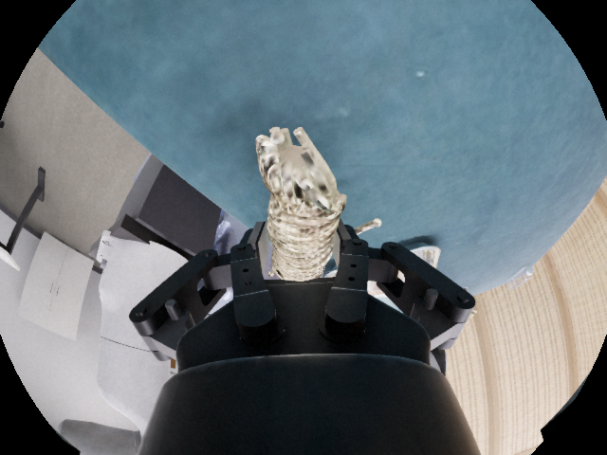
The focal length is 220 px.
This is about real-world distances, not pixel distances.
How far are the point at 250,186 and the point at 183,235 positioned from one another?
0.170 metres

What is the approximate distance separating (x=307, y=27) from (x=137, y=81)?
115 mm

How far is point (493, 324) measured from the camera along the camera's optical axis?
2.397ft

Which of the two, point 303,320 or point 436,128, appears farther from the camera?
point 436,128

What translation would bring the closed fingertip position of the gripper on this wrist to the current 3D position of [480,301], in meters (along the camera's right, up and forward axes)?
(0.900, -0.372, 0.673)

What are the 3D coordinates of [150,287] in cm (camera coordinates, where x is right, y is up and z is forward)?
(-19.6, -7.7, 22.9)

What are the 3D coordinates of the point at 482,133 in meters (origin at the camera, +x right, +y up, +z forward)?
(0.156, 0.082, 0.136)

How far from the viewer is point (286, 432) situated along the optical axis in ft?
0.056

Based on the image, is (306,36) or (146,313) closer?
(146,313)

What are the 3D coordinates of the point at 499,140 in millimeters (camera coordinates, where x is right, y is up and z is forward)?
(184, 81, 139)

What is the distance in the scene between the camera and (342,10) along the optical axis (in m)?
0.077

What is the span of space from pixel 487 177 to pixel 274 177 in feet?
0.766

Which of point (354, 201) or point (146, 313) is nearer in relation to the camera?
point (146, 313)

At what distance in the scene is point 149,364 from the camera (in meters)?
0.187

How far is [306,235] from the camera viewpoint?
123 mm

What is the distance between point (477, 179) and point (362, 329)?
0.739 ft

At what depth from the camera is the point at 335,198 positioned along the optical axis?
0.421 ft

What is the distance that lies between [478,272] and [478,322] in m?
0.627

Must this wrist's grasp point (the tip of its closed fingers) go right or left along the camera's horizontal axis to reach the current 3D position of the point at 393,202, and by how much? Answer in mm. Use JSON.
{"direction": "right", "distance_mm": 96}

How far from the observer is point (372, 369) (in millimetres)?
26

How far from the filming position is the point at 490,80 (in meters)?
0.095

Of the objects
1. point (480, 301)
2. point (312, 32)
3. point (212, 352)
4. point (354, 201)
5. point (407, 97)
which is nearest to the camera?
point (212, 352)

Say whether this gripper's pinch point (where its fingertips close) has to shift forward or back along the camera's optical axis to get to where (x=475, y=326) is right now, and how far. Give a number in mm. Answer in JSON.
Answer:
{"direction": "forward", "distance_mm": 639}

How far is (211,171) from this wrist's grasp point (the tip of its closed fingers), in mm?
95

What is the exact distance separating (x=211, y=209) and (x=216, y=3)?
1.087ft

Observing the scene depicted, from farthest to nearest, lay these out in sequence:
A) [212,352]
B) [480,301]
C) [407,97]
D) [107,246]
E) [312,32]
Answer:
[480,301], [107,246], [407,97], [312,32], [212,352]

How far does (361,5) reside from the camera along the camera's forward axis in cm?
7.3
